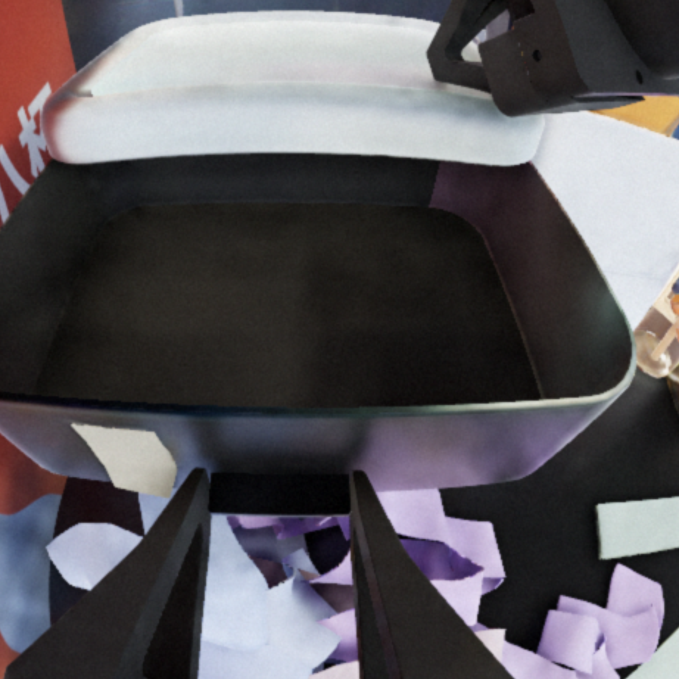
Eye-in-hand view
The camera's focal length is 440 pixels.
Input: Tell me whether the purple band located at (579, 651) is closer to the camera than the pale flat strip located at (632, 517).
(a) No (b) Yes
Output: b
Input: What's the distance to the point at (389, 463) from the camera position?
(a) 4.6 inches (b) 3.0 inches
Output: a
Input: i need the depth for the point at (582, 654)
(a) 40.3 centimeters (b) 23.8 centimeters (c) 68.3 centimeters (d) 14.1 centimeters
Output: b
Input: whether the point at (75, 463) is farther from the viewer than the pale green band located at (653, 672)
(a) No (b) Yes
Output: a
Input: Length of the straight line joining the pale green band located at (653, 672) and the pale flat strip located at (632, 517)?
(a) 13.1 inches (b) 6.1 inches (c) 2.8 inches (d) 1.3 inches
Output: b
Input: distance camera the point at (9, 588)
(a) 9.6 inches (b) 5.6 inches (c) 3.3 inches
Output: a
